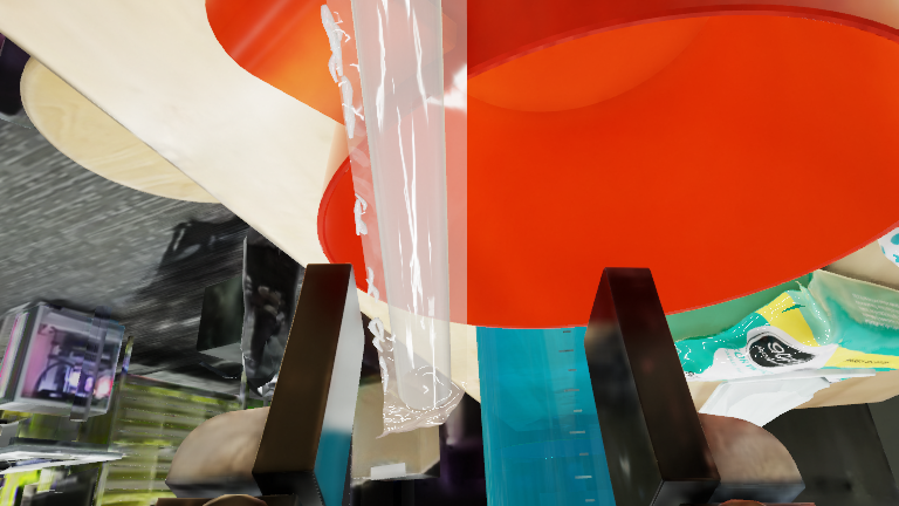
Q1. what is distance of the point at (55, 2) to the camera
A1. About 7 inches.

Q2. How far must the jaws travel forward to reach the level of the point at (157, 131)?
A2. About 5 inches along the axis.

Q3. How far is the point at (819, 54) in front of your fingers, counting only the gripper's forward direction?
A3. It's 3 inches.

